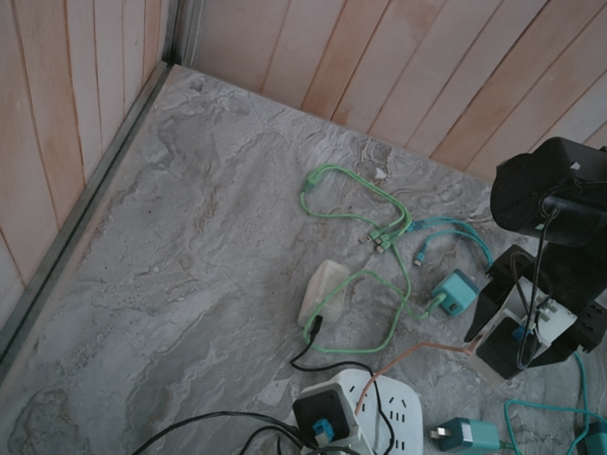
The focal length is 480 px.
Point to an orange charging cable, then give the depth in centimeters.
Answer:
(359, 402), 43.8 centimeters

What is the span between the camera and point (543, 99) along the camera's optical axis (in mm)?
729

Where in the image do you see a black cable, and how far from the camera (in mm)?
[359, 364], 476 mm

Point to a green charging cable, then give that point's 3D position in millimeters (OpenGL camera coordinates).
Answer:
[309, 180], at (7, 60, -625)

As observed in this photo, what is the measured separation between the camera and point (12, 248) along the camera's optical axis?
41.2cm

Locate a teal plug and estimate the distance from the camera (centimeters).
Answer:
(447,294), 57.7 centimeters

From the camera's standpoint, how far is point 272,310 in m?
0.51

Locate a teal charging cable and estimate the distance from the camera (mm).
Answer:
(586, 418), 559 mm

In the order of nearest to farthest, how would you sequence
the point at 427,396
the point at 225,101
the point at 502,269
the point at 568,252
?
the point at 568,252 → the point at 502,269 → the point at 427,396 → the point at 225,101

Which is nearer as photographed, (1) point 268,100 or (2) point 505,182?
(2) point 505,182

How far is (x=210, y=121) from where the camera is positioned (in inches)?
25.12

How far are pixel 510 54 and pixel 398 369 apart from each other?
1.548 feet

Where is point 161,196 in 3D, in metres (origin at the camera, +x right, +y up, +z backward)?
(-0.161, 0.035, -0.545)

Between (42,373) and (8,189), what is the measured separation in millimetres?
156

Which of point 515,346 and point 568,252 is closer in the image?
point 515,346

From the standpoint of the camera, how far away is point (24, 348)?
412 mm

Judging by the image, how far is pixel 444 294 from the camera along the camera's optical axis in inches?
22.64

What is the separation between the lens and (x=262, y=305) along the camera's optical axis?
1.678 feet

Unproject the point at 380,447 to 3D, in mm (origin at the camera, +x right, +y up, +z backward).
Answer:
(71, -201, -439)

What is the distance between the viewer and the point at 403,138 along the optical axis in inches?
31.98

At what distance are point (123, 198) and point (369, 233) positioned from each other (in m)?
0.30

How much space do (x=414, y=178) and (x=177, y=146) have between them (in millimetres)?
344
